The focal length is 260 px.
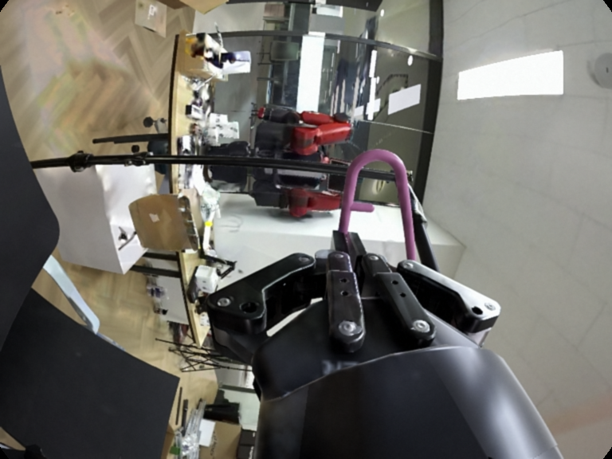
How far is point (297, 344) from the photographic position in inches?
3.03

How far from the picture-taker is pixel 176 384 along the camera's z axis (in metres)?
0.65

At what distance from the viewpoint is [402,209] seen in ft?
0.52

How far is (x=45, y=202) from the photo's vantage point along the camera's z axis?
1.205 ft

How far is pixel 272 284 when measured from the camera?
105mm

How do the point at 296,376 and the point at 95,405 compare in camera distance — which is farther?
the point at 95,405

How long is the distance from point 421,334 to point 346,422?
0.05 m

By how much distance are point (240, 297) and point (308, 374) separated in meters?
0.04

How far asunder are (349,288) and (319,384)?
0.06 meters

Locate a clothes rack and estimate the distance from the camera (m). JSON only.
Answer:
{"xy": [81, 161], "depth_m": 0.437}

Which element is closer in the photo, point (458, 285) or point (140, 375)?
point (458, 285)

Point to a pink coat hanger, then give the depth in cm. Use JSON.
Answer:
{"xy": [396, 161], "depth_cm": 14.0}

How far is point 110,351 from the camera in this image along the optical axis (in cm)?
57.2

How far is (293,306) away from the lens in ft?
0.41

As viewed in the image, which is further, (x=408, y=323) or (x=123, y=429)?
(x=123, y=429)

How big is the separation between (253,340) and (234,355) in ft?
0.05

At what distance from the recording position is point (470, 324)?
87 millimetres

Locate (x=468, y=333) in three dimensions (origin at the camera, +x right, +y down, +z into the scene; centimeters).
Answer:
(7.0, 4.5, 9.0)

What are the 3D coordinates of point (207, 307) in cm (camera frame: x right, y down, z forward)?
(-3.6, 2.9, 8.8)
